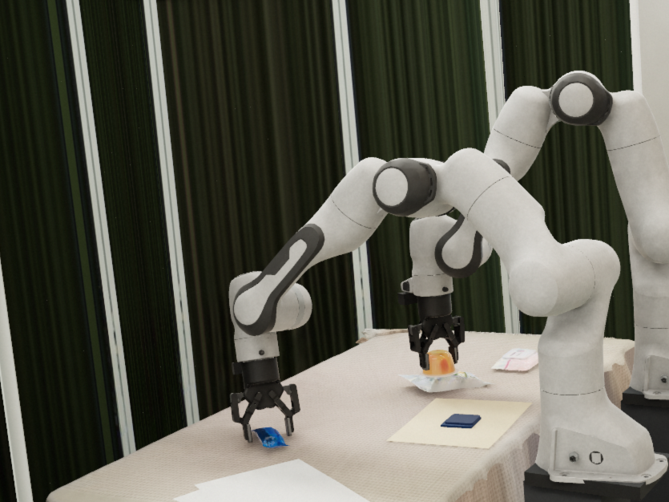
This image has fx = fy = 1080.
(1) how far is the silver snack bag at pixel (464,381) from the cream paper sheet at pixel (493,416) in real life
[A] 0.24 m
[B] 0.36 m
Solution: A
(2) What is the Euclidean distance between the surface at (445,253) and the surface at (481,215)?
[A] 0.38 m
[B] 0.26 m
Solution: A
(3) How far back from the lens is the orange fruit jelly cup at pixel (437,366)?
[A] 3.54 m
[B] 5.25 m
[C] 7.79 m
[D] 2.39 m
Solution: D
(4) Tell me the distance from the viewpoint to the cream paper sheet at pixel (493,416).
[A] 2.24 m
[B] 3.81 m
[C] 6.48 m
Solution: A
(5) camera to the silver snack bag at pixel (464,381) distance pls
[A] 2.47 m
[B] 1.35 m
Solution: A
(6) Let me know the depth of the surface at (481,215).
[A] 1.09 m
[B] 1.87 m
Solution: B
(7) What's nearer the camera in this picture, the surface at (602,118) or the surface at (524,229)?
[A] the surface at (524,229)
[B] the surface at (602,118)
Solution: A
